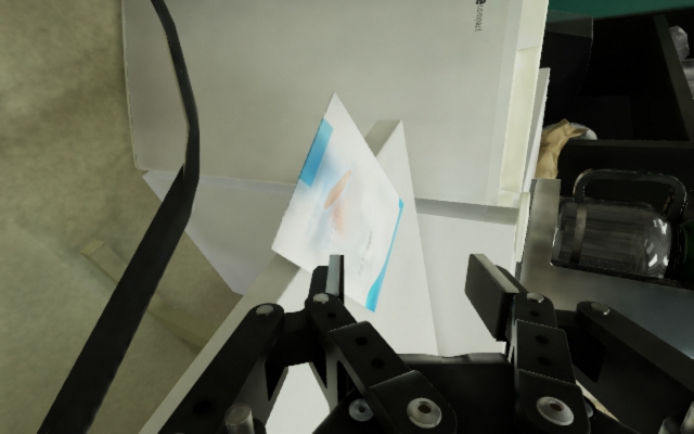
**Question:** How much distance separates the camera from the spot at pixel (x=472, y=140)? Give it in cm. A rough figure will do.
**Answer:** 42

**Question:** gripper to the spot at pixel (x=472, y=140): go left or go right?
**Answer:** right

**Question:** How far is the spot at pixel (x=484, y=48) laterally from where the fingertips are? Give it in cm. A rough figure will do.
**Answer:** 13 to the right

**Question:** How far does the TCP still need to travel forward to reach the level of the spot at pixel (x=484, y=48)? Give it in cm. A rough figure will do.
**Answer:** 29

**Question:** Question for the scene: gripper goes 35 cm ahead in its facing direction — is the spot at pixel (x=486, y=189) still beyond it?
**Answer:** No

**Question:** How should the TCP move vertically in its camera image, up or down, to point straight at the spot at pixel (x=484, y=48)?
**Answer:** up

